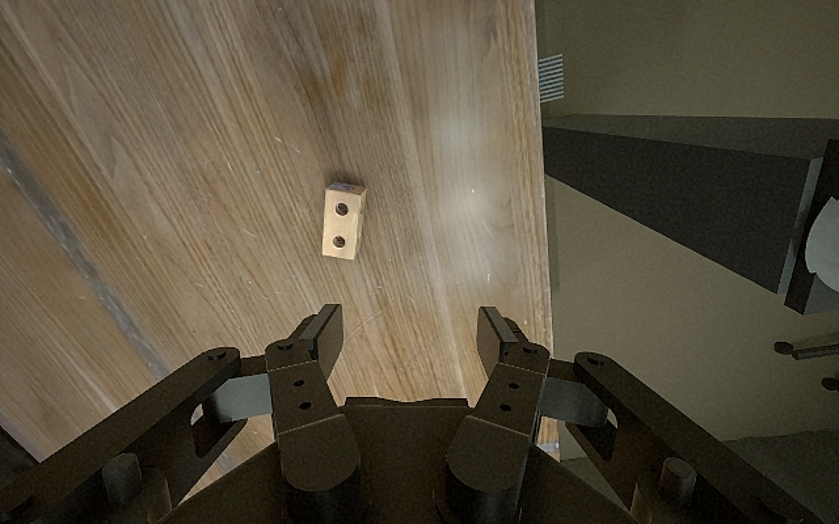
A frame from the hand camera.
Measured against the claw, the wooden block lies left.
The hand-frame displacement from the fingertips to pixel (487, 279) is 7.7 cm right, 3.5 cm down and 18.8 cm forward.
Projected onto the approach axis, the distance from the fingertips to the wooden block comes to 15.1 cm.
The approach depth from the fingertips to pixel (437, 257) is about 18.4 cm.
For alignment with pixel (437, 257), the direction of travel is right.
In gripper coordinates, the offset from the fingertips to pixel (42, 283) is 39.7 cm left, 4.2 cm down and 20.2 cm forward.
